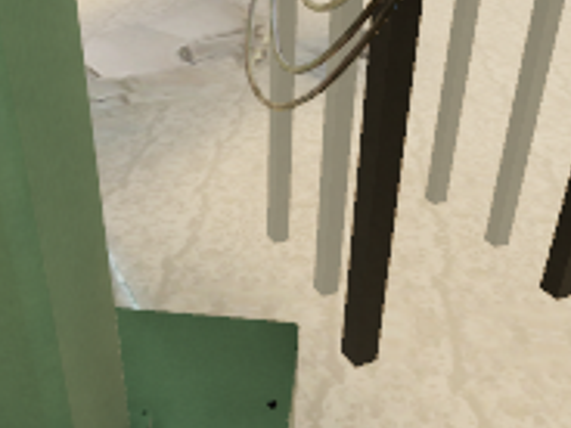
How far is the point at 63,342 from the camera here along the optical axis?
48.8cm

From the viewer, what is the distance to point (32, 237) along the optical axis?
1.407 feet

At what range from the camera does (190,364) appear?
31.02 inches

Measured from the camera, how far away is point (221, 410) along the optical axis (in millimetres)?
726

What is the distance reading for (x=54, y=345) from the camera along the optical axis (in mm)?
474
